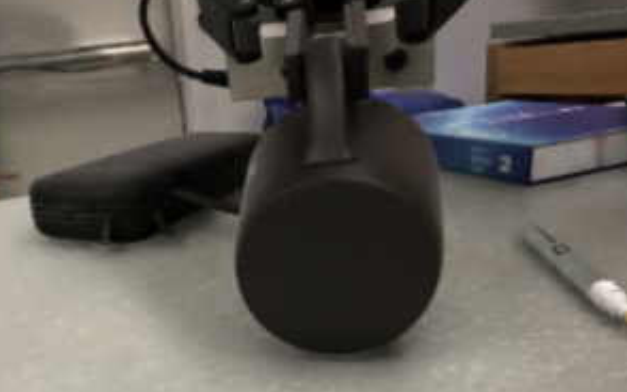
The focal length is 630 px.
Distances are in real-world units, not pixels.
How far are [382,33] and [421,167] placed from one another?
56 millimetres

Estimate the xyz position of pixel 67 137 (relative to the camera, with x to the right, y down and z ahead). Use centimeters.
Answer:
(-80.1, -19.0, 199.5)

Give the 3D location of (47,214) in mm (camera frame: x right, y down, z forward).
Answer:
(-181, 12, 411)

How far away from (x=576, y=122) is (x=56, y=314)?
0.474 metres

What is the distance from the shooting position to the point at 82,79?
199.1 cm

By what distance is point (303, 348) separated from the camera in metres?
0.242

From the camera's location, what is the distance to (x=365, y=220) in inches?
8.66

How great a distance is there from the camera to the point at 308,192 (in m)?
0.217

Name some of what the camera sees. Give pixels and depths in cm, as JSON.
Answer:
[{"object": "black zippered case", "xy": [126, 190], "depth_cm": 39.5}, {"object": "silver marker", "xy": [596, 286], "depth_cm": 28.4}]

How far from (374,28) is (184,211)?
23.1 centimetres

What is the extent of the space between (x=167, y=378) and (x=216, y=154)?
0.286m

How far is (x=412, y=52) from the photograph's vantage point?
41.4cm

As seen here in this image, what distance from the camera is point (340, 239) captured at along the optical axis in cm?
22.3

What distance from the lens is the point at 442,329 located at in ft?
0.883

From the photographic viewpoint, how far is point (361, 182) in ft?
0.705
